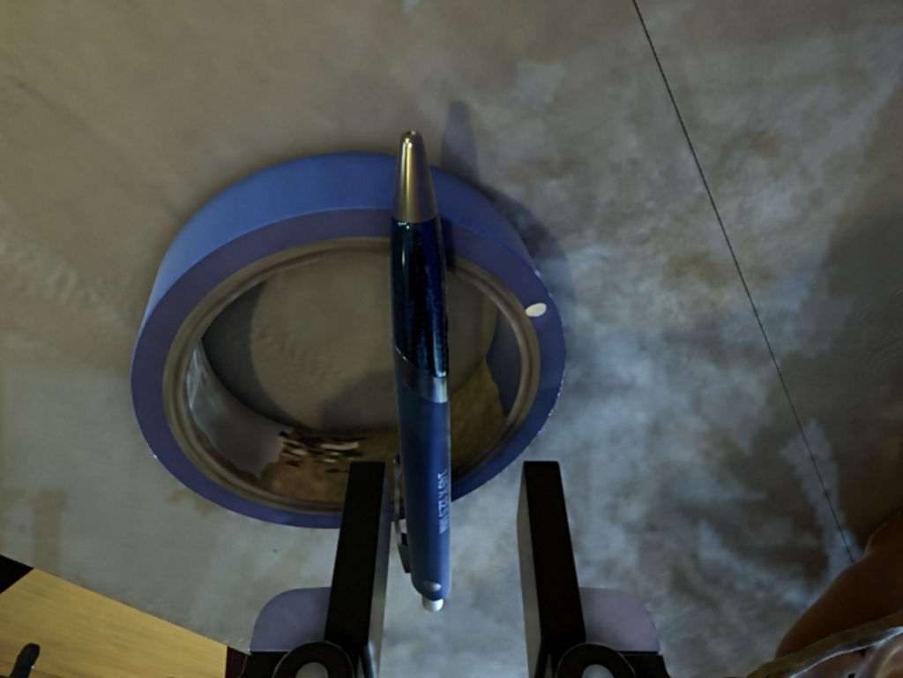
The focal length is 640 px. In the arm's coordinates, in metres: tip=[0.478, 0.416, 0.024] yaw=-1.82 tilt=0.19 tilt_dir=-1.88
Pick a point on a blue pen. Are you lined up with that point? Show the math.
Blue pen: pixel (423, 344)
Where the gripper would land: (443, 447)
Error right in the picture ~ -0.004 m
Error up in the picture ~ 0.031 m
Picture right, in the arm's axes = (cos(yaw), sin(yaw)) = (cos(-1.82), sin(-1.82)) = (-0.247, -0.969)
Picture up, in the arm's axes = (-sin(yaw), cos(yaw)) = (0.969, -0.247)
Move = error right * picture right + error up * picture up = -0.004 * (-0.247, -0.969) + 0.031 * (0.969, -0.247) = (0.031, -0.004) m
Goal = tip + move = (0.478, 0.416) + (0.031, -0.004) = (0.509, 0.412) m
Distance to move = sqrt(0.031**2 + (-0.004)**2) = 0.031 m
Lined up (within 0.02 m)? 0.031 >= 0.02, so no
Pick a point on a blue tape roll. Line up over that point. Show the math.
Blue tape roll: pixel (328, 190)
Where the gripper would land: (443, 447)
Error right in the picture ~ -0.018 m
Error up in the picture ~ 0.056 m
Picture right, in the arm's axes = (cos(yaw), sin(yaw)) = (cos(-1.82), sin(-1.82)) = (-0.247, -0.969)
Picture up, in the arm's axes = (-sin(yaw), cos(yaw)) = (0.969, -0.247)
Move = error right * picture right + error up * picture up = -0.018 * (-0.247, -0.969) + 0.056 * (0.969, -0.247) = (0.059, 0.004) m
Goal = tip + move = (0.478, 0.416) + (0.059, 0.004) = (0.537, 0.420) m
Distance to move = sqrt(0.059**2 + 0.004**2) = 0.059 m
Lined up to begin with (within 0.02 m)? 0.059 >= 0.02, so no
